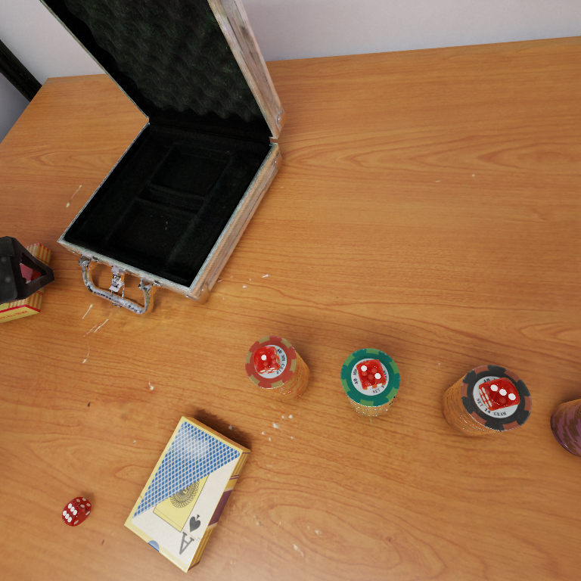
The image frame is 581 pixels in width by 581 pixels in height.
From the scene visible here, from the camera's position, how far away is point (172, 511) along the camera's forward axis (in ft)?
0.877

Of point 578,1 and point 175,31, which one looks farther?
point 578,1

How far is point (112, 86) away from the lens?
587 millimetres

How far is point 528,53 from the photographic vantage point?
416 millimetres

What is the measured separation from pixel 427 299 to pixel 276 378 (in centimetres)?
16.5

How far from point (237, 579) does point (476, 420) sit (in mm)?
214

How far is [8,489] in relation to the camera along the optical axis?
32.5cm

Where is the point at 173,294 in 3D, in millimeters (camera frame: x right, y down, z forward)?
(-131, 5, 379)

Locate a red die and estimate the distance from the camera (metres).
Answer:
(262, 360), 0.238 metres

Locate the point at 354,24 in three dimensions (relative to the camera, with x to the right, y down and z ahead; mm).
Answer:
(86, -360, 459)

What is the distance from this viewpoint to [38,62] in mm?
625

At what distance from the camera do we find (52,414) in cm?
34.8

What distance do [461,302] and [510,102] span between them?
0.856 ft

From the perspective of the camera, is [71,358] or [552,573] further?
[71,358]

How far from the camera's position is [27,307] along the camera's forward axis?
39.4 centimetres

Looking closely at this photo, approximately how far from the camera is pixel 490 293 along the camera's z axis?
0.306 metres

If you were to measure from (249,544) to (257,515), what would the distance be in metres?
0.020

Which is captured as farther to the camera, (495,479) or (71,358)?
(71,358)
